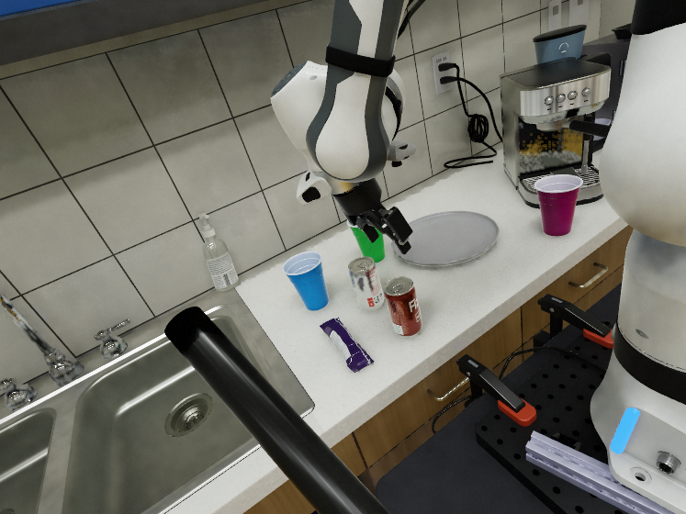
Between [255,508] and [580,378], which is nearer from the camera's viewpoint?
[580,378]

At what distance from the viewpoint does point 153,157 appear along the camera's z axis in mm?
886

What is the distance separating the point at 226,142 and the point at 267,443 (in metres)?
0.950

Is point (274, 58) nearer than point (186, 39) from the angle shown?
No

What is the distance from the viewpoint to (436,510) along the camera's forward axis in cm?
45.1

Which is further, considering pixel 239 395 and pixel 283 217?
pixel 283 217

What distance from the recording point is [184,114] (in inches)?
35.05

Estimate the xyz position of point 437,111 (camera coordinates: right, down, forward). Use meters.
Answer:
(0.323, -0.497, 1.264)

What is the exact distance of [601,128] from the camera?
799mm

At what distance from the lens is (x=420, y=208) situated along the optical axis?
114.2cm

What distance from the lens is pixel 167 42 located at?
0.831 metres

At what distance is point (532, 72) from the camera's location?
976mm

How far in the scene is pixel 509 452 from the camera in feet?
1.512

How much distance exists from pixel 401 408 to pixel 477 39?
3.997 feet

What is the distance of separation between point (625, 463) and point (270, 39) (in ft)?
3.454

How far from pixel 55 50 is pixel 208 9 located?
0.312 meters

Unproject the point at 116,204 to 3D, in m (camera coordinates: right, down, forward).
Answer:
(-0.537, -0.125, 0.877)
